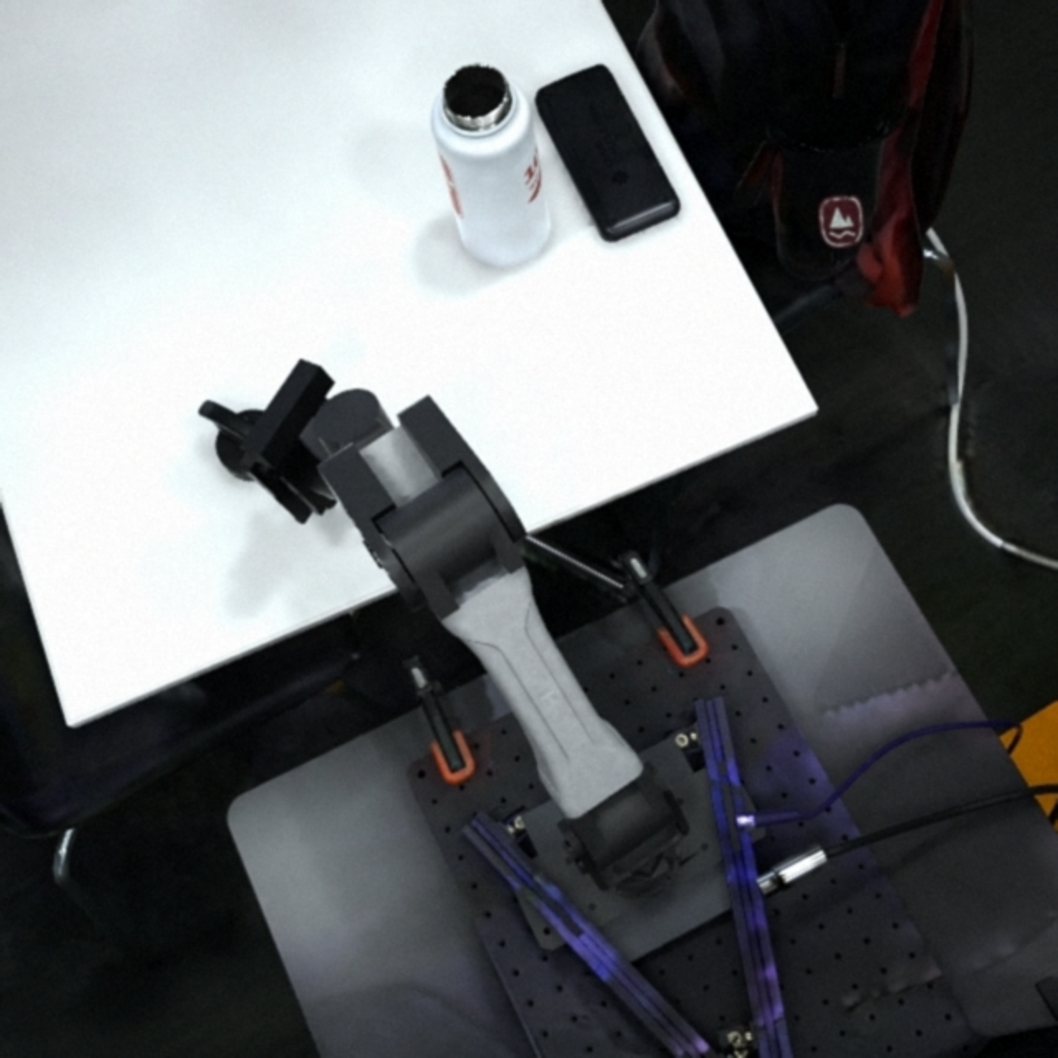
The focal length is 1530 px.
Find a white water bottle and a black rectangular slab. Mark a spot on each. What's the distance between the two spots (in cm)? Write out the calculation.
White water bottle: pixel (505, 212), depth: about 143.8 cm
Black rectangular slab: pixel (615, 144), depth: about 154.7 cm
Offset across the image: about 14.2 cm
Depth offset = 154.7 - 143.8 = 10.9 cm
Distance = sqrt(offset across the image^2 + depth offset^2) = sqrt(14.2^2 + 10.9^2) = 17.9 cm
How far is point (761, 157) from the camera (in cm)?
160.2
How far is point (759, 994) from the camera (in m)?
1.160
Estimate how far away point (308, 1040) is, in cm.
199.9
